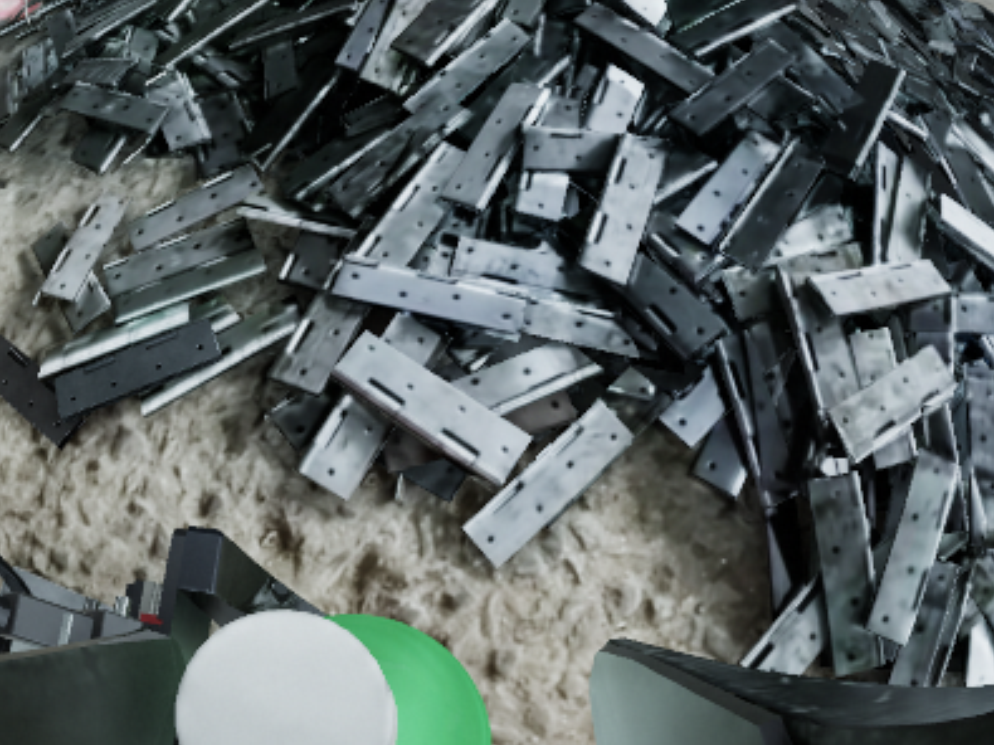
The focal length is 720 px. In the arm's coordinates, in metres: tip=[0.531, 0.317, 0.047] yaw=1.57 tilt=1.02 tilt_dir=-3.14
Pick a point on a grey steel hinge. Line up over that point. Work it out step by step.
Grey steel hinge: at (134, 368)
Spot straight below the gripper: (389, 669)
Error right in the picture: about -0.197 m
Error up in the picture: about 0.225 m
Picture right, in the arm's axes = (cos(yaw), sin(yaw)) = (cos(1.57), sin(1.57)) = (0.001, 1.000)
Picture up, in the arm's axes = (-sin(yaw), cos(yaw)) = (-1.000, 0.001)
Move = error right * picture right + error up * picture up = -0.197 * (0.001, 1.000) + 0.225 * (-1.000, 0.001) = (-0.225, -0.197) m
Target = tip + move = (0.531, 0.317) + (-0.225, -0.197) = (0.306, 0.120) m
Distance to move = sqrt((-0.225)^2 + (-0.197)^2) = 0.299 m
Already lined up (within 0.02 m)? 0.299 >= 0.02, so no
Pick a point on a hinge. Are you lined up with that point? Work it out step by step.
Hinge: at (444, 416)
Spot straight below the gripper: (389, 669)
Error right in the picture: about 0.016 m
Error up in the picture: about 0.179 m
Picture right, in the arm's axes = (cos(yaw), sin(yaw)) = (cos(1.57), sin(1.57)) = (0.001, 1.000)
Picture up, in the arm's axes = (-sin(yaw), cos(yaw)) = (-1.000, 0.001)
Move = error right * picture right + error up * picture up = 0.016 * (0.001, 1.000) + 0.179 * (-1.000, 0.001) = (-0.179, 0.016) m
Target = tip + move = (0.531, 0.317) + (-0.179, 0.016) = (0.352, 0.333) m
Distance to move = sqrt((-0.179)^2 + 0.016^2) = 0.180 m
Lined up (within 0.02 m)? 0.180 >= 0.02, so no
